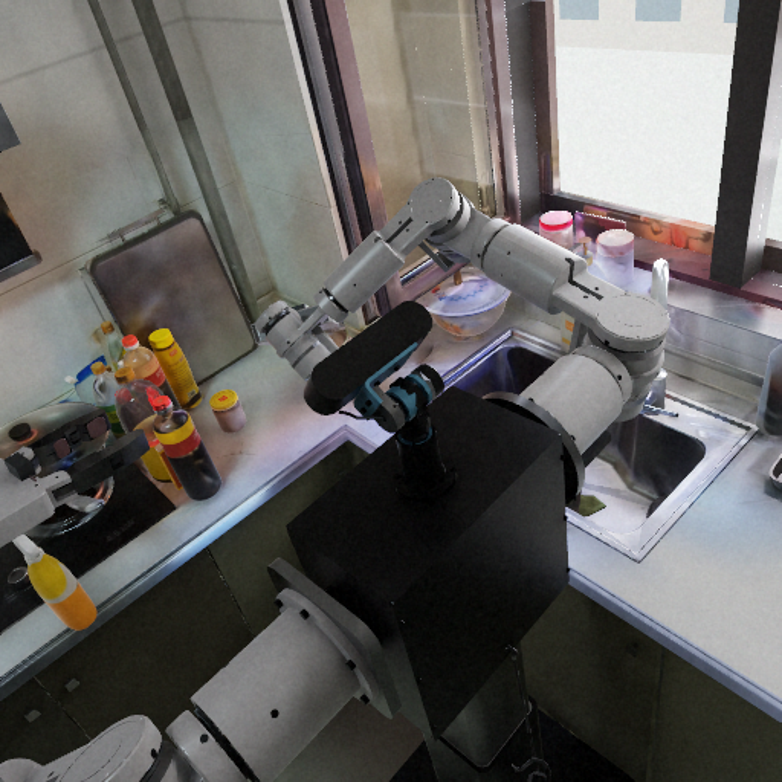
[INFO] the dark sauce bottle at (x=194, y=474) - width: 0.08 m
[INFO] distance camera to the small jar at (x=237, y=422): 1.73 m
